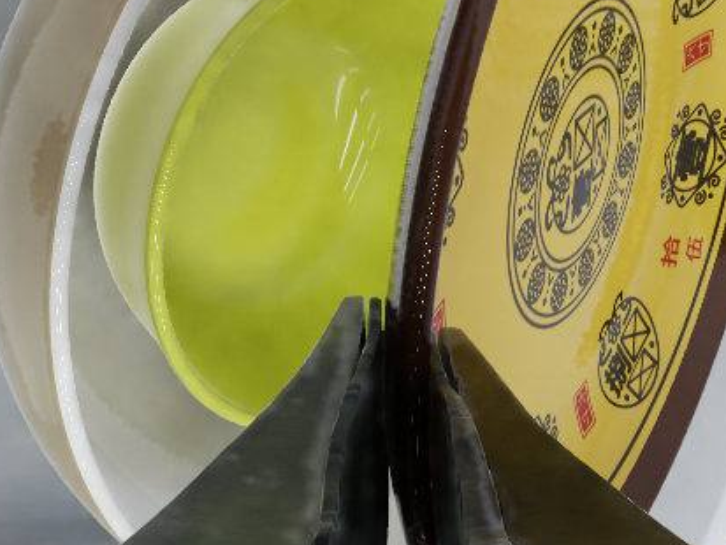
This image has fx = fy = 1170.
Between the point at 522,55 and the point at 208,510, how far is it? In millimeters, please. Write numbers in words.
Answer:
ninety-six millimetres
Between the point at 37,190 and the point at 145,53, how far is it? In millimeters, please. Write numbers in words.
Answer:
seventy-five millimetres
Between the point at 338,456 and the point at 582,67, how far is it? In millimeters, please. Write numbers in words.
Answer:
one hundred two millimetres
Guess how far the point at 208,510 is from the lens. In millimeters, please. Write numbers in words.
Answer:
eighty-seven millimetres
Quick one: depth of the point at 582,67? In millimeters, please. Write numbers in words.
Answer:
one hundred eighty-three millimetres
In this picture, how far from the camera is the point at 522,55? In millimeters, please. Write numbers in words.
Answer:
one hundred sixty-three millimetres
